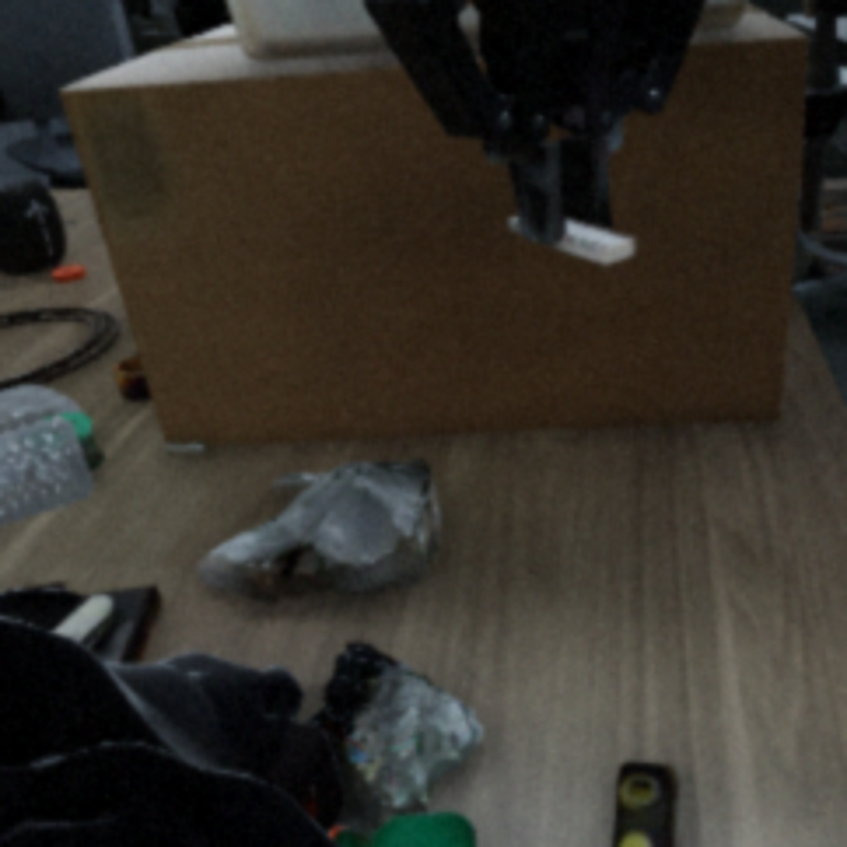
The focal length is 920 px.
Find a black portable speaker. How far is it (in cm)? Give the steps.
Position in the image: (22, 236)
Edge pixels: (1, 178), (32, 272)
Size in pixels = sqrt((32 - 1)^2 + (272 - 178)^2) = 99 px
True size ≈ 10.7 cm
Depth = focal length * true size / size in pixels = 920 * 10.7 / 99 = 99.4 cm
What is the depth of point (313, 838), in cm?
25.0
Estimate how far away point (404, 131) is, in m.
0.574
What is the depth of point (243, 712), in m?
0.377
